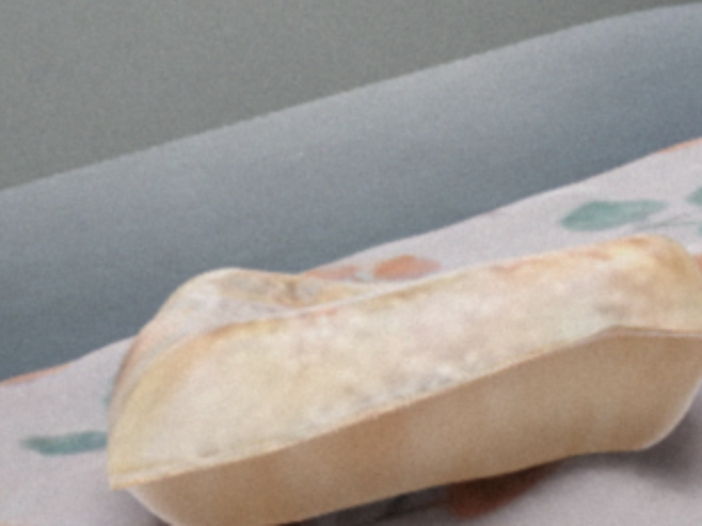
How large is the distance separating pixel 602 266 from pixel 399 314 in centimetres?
3.5

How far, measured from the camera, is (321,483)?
0.25 m

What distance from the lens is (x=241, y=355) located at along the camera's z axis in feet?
0.83

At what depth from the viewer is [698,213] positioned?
16.19 inches

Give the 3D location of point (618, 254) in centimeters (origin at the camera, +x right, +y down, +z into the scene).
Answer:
(4.5, -0.1, 25.0)

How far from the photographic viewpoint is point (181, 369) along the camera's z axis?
255mm

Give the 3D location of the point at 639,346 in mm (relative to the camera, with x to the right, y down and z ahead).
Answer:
(47, 14, 242)

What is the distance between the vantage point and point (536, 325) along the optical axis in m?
0.24

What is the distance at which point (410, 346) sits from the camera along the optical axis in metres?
0.25

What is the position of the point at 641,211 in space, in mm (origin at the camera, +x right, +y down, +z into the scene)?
(83, -15, 425)

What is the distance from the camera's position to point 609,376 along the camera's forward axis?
246mm

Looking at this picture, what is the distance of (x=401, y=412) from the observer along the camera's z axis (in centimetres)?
24.6

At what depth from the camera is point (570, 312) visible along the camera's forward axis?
24.5 cm

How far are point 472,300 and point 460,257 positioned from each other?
0.554 feet
